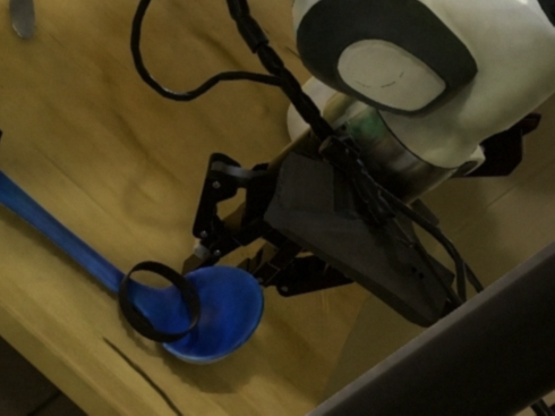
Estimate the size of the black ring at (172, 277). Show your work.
Physical span ≈ 5.7 cm
Edge pixels: (129, 272), (188, 331)
Apparent span = sqrt((188 - 129)^2 + (331 - 272)^2) = 83 px
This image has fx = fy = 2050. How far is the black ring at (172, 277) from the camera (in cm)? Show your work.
Depth = focal length * physical span / apparent span = 2050 * 5.7 / 83 = 140.8 cm
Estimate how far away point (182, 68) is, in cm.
158.9
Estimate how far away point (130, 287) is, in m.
1.393
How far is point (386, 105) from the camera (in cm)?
123.6
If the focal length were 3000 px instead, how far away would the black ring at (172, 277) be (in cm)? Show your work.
Depth = focal length * physical span / apparent span = 3000 * 5.7 / 83 = 206.0 cm
